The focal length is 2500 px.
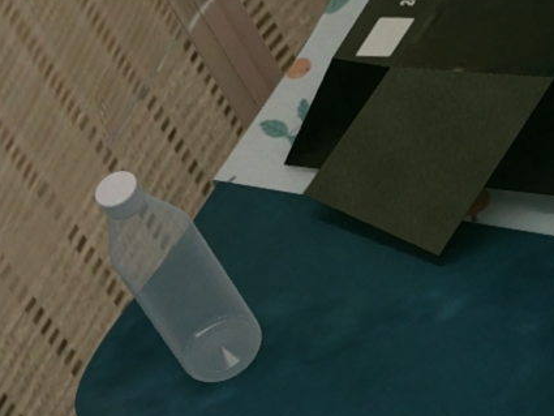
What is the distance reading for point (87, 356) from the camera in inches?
77.83

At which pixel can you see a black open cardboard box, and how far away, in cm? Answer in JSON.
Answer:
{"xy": [548, 95], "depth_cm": 168.9}

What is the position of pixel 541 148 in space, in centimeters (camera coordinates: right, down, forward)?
(17.5, -4.0, 166.0)

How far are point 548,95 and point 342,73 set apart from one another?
15.5 cm

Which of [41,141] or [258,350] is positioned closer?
[258,350]

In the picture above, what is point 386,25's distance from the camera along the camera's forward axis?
67.09 inches

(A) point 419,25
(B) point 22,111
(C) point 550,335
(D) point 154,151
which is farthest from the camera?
(D) point 154,151

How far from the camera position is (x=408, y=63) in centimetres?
166.2

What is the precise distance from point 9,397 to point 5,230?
0.131 meters

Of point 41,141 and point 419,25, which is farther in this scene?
point 41,141

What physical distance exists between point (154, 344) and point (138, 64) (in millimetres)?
348

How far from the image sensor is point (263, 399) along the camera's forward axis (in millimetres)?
1637

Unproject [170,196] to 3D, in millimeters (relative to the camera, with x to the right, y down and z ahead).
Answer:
(-87, -10, 2041)

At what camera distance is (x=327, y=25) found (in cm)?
184.4

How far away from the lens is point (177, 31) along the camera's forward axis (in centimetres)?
202.2

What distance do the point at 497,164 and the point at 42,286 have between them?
0.454 m

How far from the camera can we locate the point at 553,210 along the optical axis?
164.4cm

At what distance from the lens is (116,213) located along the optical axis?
155.5 centimetres
